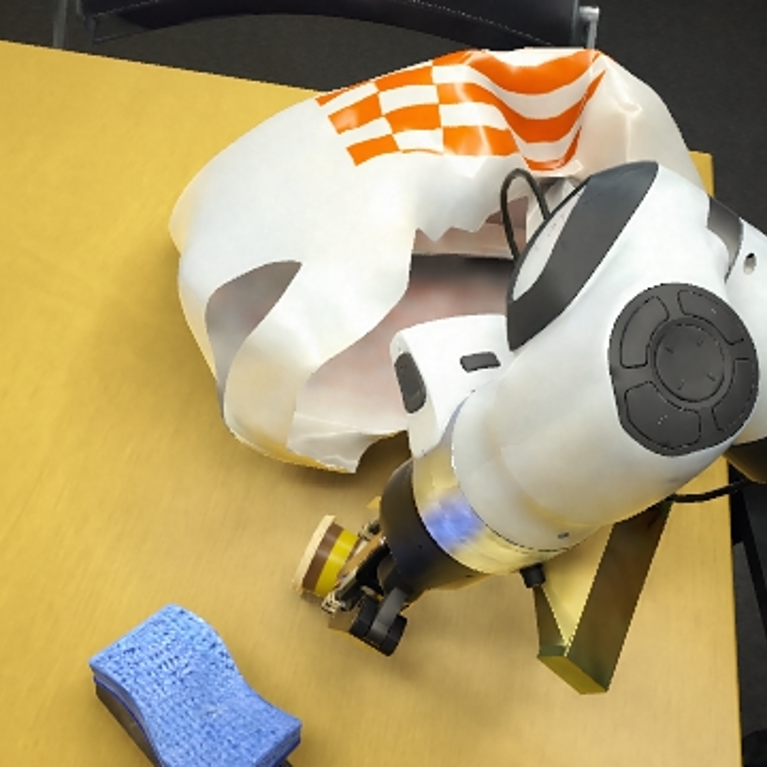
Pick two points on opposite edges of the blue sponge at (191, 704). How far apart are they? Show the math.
True size ≈ 6.4 cm
Endpoints: (149, 745), (235, 664)
Size in the image = √((235 - 149)² + (745 - 664)²) = 118 px
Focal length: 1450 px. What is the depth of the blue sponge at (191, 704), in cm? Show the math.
Depth = focal length · true size / size in the image = 1450 · 6.4 / 118 = 78.6 cm
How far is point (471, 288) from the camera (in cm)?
111.8
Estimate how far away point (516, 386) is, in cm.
62.2
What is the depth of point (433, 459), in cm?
68.9
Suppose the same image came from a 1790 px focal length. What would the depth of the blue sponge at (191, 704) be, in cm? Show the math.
Depth = focal length · true size / size in the image = 1790 · 6.4 / 118 = 97.1 cm
